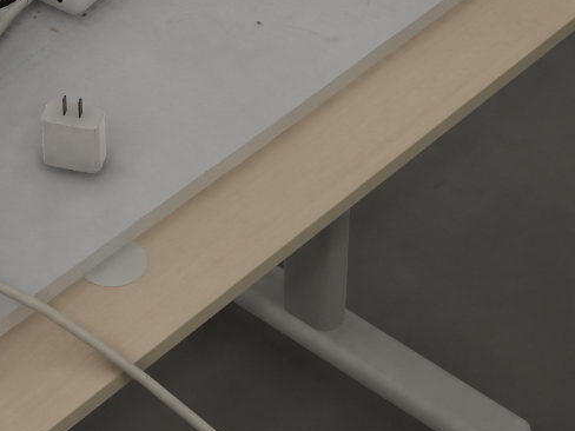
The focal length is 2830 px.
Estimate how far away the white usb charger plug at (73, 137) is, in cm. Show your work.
Actual size ~ 5.5 cm
Edges: (72, 102), (74, 170)
Size in pixels = sqrt((74 - 72)**2 + (170 - 102)**2) = 68 px
Distance from the camera = focal length * actual size / size in pixels = 2830 * 5.5 / 68 = 228.9 cm
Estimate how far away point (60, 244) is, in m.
2.196
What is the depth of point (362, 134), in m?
2.319
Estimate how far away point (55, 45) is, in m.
2.382
